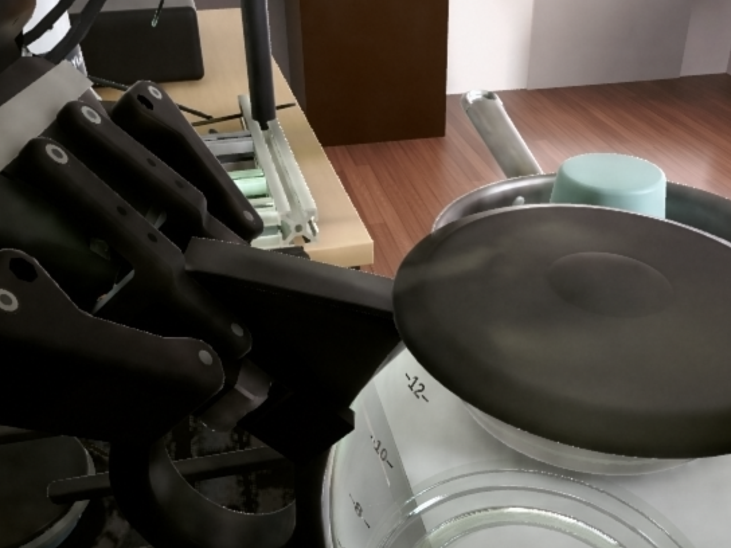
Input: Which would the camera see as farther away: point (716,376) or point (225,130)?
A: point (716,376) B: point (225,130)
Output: B
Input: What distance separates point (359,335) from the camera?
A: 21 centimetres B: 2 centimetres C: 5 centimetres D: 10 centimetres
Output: A
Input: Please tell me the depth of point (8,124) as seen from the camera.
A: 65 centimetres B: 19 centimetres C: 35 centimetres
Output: B
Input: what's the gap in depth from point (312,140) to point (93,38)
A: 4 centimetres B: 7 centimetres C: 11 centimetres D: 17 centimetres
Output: D
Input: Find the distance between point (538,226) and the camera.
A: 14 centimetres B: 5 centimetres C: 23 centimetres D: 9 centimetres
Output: C
